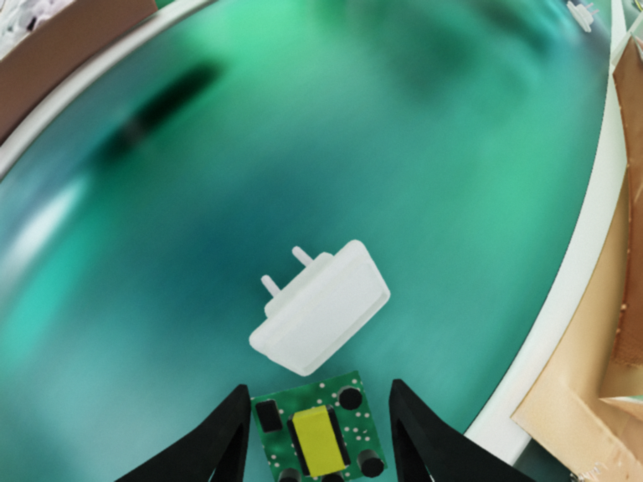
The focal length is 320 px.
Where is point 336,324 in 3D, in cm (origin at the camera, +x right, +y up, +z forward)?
(0.6, -3.0, 11.2)

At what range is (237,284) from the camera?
154mm

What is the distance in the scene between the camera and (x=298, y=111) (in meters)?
0.191

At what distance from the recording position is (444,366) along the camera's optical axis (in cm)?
14.0

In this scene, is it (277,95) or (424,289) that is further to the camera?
(277,95)

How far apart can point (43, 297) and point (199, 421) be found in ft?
0.435

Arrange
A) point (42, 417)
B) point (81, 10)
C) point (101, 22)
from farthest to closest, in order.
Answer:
1. point (101, 22)
2. point (81, 10)
3. point (42, 417)

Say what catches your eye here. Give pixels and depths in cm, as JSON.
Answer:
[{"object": "white plug", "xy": [577, 12], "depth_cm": 25.8}, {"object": "green circuit board", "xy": [343, 443], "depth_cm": 9.7}, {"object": "cardboard sheet", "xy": [573, 400], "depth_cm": 12.6}]

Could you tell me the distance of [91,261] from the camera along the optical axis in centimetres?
15.6

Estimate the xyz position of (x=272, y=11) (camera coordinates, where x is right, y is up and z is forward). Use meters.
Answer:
(-0.046, 0.214, 0.238)

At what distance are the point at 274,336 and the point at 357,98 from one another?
166 millimetres

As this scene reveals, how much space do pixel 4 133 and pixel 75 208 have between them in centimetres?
17.2

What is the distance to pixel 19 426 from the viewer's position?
0.379 ft

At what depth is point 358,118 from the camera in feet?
0.623

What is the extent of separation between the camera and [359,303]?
114 millimetres

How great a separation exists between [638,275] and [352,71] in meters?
0.250

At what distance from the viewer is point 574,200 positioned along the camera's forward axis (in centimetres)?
17.3

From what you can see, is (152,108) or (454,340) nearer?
(454,340)
